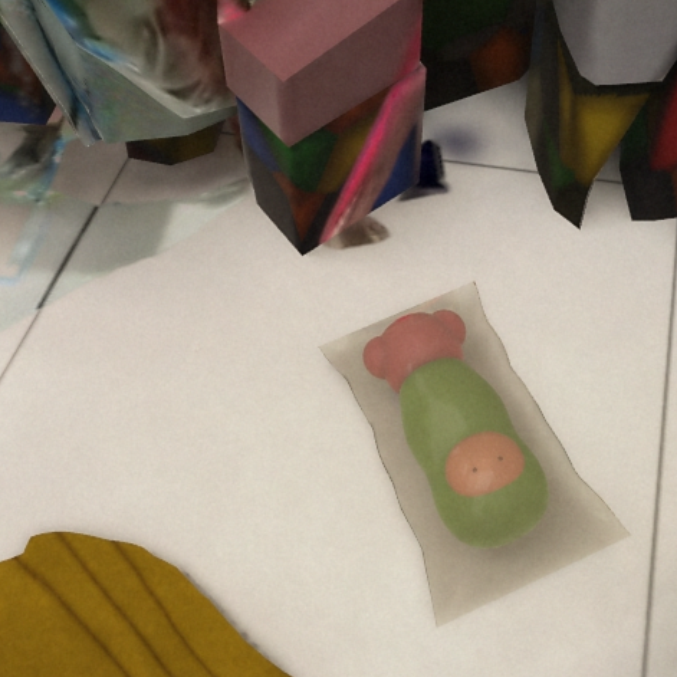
Input: Which one is closer up, point (246, 76) or the green toy at (532, 512)?
Output: the green toy at (532, 512)
Input: I'd like to know the distance between point (78, 647) and the green toy at (532, 512). No need to be exact.
Output: 24 centimeters
Input: Estimate the real-world distance between point (78, 5) and point (246, 76). No need to be exact.
Output: 9 centimeters
Input: How far does the camera sit from point (78, 647)? No need to be exact.
Output: 33 centimeters
Input: Determine whether point (634, 16) is positioned farther from the camera than point (92, 56).
Output: no
